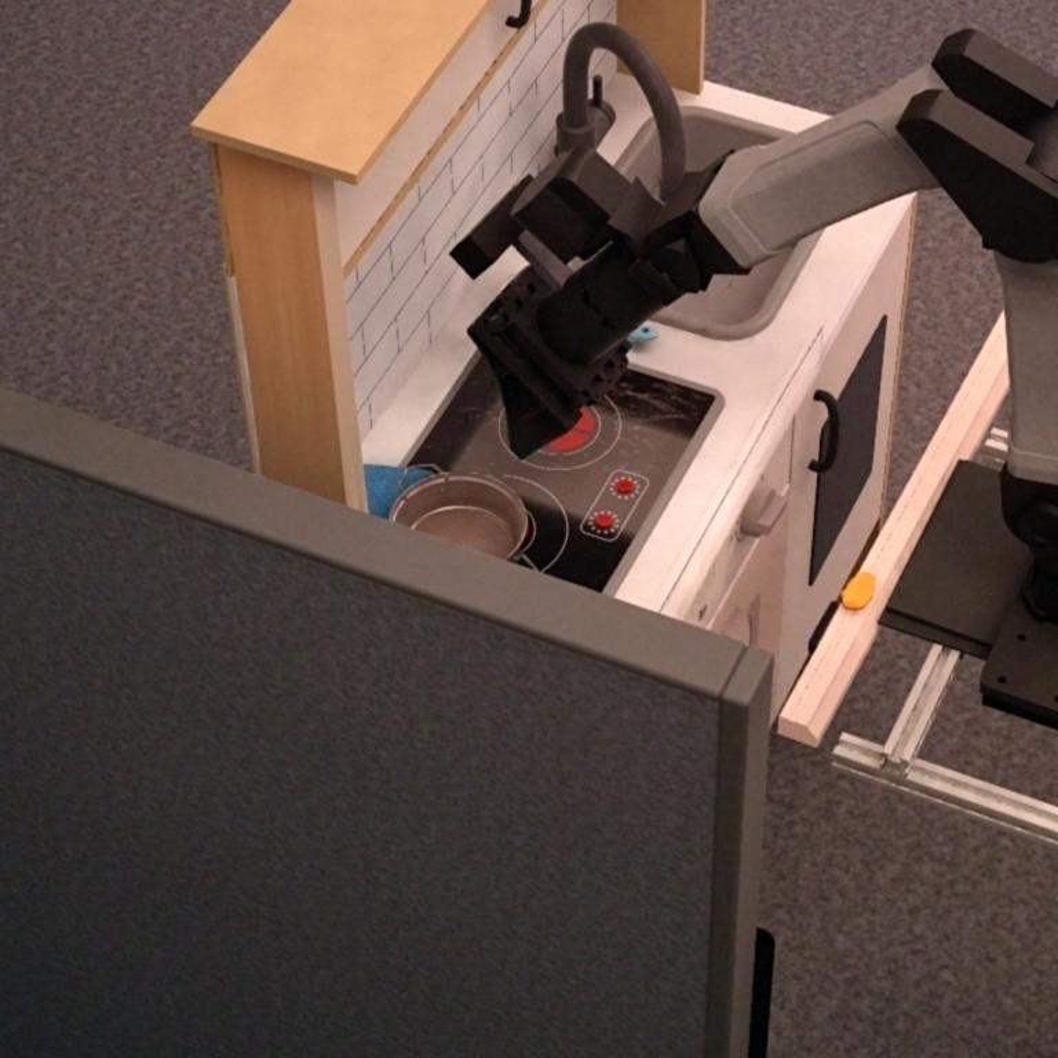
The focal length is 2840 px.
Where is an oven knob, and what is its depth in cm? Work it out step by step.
Position in the image: (765, 510)
Endpoints: (749, 535), (775, 489)
Apparent size = sqrt((775 - 749)^2 + (535 - 489)^2) = 53 px
Real size: about 4.1 cm
Distance from the camera = focal length * real size / apparent size = 2840 * 4.1 / 53 = 219.7 cm
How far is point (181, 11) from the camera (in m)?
3.48
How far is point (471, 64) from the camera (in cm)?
192.1
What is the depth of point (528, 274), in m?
1.99
